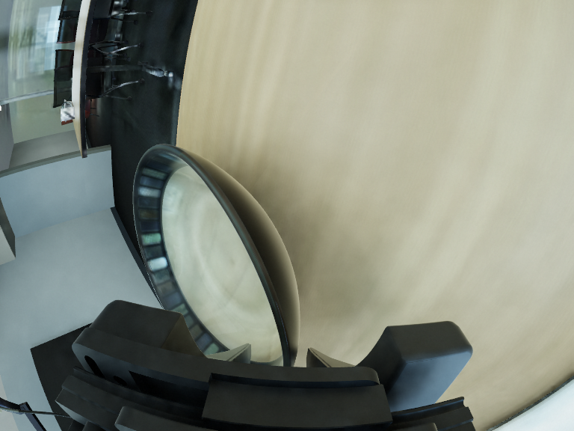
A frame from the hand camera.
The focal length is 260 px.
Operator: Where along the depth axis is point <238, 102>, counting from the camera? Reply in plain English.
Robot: Around 0.172 m.
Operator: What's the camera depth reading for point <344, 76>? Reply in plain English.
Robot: Roughly 0.117 m from the viewpoint.
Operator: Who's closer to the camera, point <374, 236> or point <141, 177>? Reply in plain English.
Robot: Point <374, 236>, it seems.
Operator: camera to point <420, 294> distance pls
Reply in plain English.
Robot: It's about 0.121 m away.
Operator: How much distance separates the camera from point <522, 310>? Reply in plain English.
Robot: I'd say 0.082 m.
